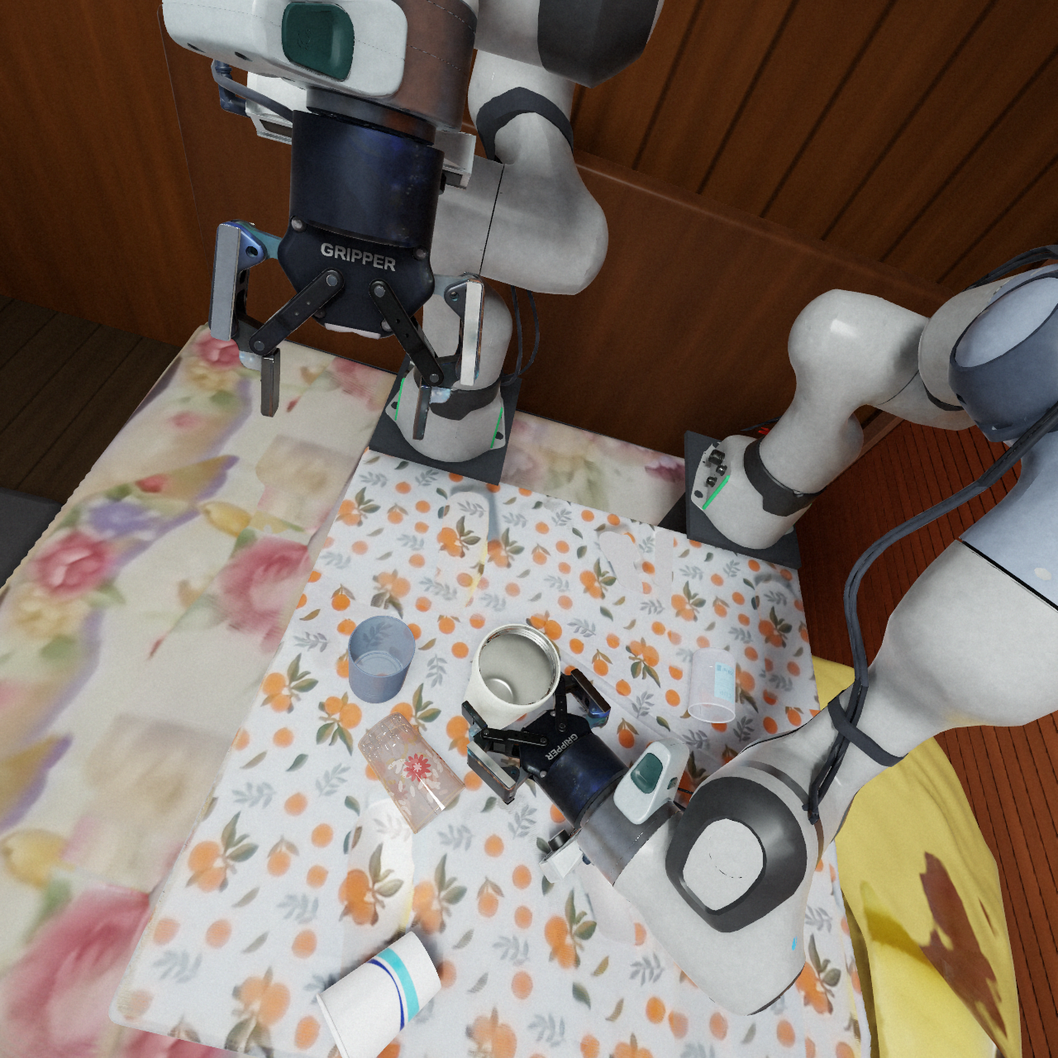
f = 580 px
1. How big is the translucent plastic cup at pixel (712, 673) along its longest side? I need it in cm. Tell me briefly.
Roughly 9.6 cm at its longest.
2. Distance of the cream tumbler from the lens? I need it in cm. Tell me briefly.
Around 65.4 cm.
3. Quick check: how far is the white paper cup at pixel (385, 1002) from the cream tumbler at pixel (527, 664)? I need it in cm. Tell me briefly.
~31.6 cm
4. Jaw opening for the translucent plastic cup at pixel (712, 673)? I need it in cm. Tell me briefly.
roughly 5.5 cm
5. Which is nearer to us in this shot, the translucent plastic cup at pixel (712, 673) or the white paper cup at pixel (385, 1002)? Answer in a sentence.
I'd say the white paper cup.
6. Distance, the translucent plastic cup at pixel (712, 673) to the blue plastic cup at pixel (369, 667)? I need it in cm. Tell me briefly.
Around 42.1 cm.
